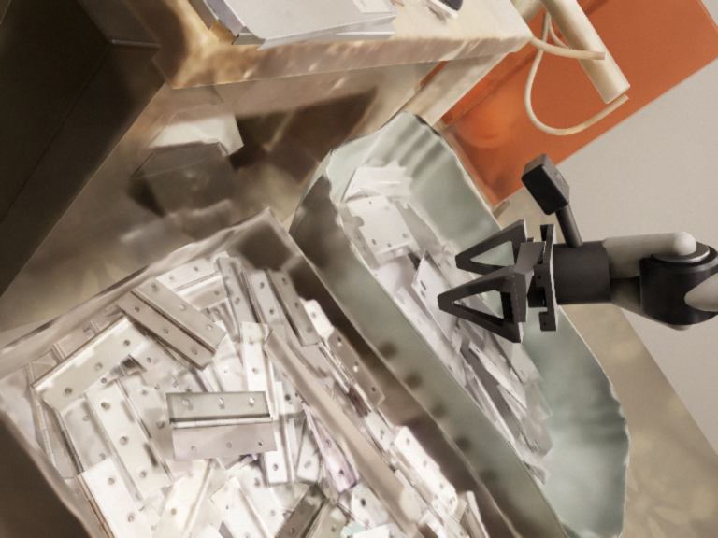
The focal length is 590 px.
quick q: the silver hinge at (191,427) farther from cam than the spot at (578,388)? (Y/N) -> N
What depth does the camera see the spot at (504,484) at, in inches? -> It's roughly 18.9 in from the lens.
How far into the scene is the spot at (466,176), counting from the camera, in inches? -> That's 25.3 in.
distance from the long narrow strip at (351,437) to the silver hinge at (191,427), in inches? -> Best guess: 5.1 in.
